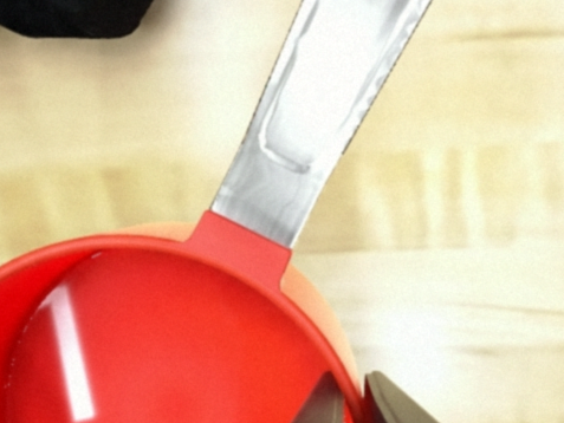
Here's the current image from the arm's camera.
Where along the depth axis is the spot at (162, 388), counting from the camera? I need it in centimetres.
13.8cm
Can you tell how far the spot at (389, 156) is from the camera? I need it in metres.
0.175m
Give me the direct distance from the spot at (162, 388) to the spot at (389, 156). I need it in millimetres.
78mm
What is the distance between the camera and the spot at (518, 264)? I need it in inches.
7.0in
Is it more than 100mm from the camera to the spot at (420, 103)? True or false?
true
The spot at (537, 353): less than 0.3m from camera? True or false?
true
